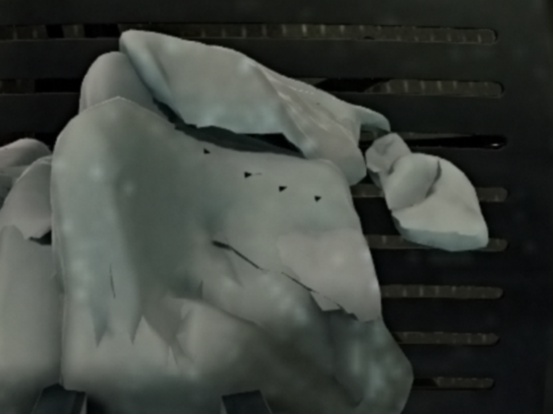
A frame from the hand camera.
Query: Tell me the depth offset from pixel <80, 196> to the black chair at <531, 158>.
Result: 20.2 centimeters.
Query: How long would a straight line from the black chair at <531, 158> to pixel <328, 23> be?
Result: 11.9 centimeters.
Query: How far away from the viewer does pixel <37, 356> sit?
Result: 8.8 centimeters.
Query: farther from camera: pixel <425, 277> than pixel <287, 326>? Write 1 for yes and 0 for no.
Result: 1
